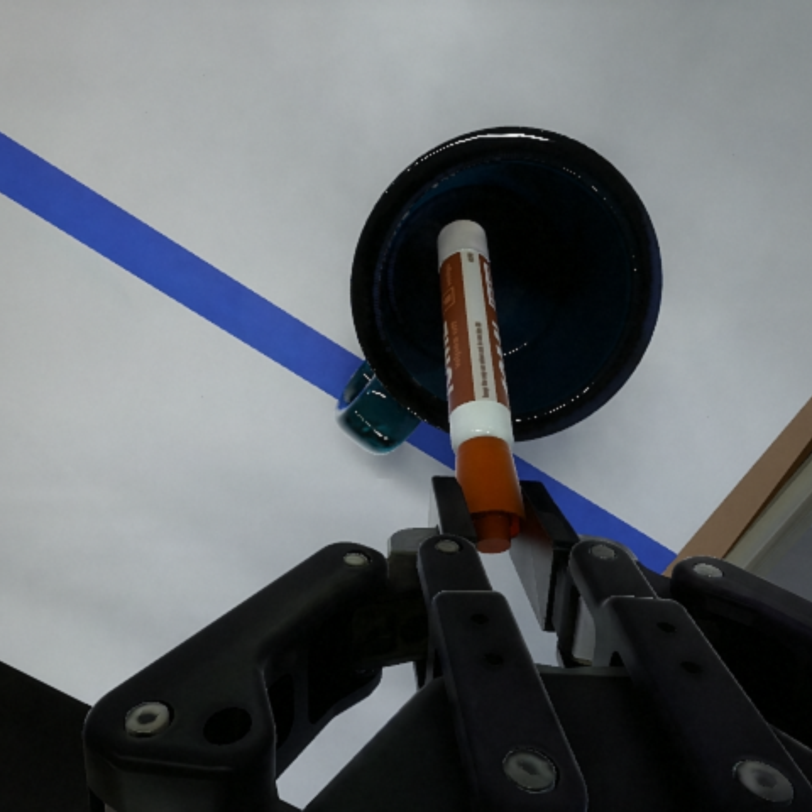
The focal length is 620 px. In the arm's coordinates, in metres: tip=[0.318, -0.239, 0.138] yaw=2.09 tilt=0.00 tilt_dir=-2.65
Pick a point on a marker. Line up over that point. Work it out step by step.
Marker: pixel (476, 416)
Where the gripper would land: (436, 385)
Offset right in the picture ~ -0.004 m
Offset up in the picture ~ 0.025 m (measured in the arm's xy plane; from this camera angle, the point appears below the landing spot)
Picture right, in the arm's axes = (cos(yaw), sin(yaw)) = (cos(2.09), sin(2.09)) = (-0.496, 0.868)
Picture up, in the arm's axes = (-sin(yaw), cos(yaw)) = (-0.868, -0.496)
Move = offset right * picture right + offset up * picture up = -0.004 * (-0.496, 0.868) + 0.025 * (-0.868, -0.496) = (-0.020, -0.016) m
Target = tip + move = (0.318, -0.239) + (-0.020, -0.016) = (0.298, -0.255) m
Distance to move = sqrt((-0.020)**2 + (-0.016)**2) = 0.026 m
Lined up already (within 0.02 m)? 0.026 >= 0.02, so no
